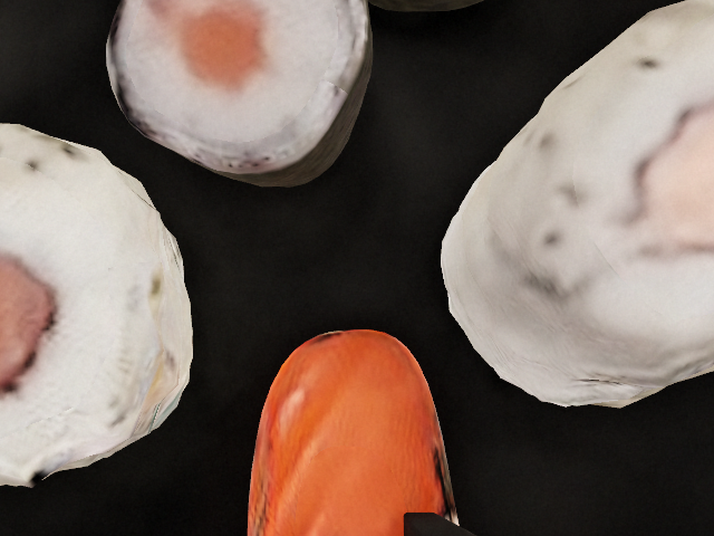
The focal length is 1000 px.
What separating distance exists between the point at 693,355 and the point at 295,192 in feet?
0.213

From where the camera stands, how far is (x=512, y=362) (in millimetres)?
133

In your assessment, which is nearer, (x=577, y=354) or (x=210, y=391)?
(x=577, y=354)

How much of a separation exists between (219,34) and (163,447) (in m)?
0.063

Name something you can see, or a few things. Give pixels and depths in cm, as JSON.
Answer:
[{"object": "salmon maki", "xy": [276, 56], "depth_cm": 11.8}]

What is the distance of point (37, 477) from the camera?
0.367 feet

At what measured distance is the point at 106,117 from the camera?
0.153 meters

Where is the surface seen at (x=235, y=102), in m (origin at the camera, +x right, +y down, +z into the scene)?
(-0.014, -0.020, 0.117)

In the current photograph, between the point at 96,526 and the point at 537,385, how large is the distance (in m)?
0.067

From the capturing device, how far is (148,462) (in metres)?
0.148

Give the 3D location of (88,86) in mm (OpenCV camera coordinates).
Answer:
(-42, -28, 154)

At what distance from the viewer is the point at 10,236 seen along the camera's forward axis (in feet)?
0.375

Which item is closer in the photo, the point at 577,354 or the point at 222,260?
the point at 577,354

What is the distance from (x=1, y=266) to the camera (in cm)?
11.4

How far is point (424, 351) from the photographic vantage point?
5.90 inches

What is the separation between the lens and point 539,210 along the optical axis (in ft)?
0.378

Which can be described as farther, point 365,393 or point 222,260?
point 222,260

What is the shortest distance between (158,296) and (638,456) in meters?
0.076
